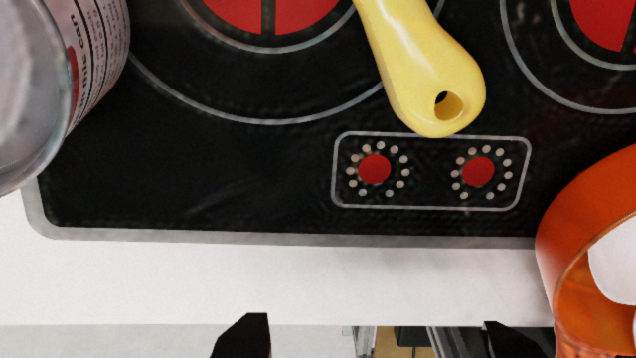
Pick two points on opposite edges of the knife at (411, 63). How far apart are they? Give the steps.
Real size ≈ 2.5 cm
Endpoints: (380, 75), (461, 45)
Size in pixels = √((461 − 380)² + (75 − 45)²) = 86 px
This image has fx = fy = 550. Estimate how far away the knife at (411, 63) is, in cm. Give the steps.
Distance from the camera = focal length × real size ÷ size in pixels = 550 × 2.5 ÷ 86 = 16.0 cm
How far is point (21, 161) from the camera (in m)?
0.129
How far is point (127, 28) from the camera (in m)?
0.158
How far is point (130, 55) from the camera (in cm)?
16.5
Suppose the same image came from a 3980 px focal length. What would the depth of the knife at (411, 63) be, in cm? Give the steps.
Distance from the camera = focal length × real size ÷ size in pixels = 3980 × 2.5 ÷ 86 = 115.7 cm
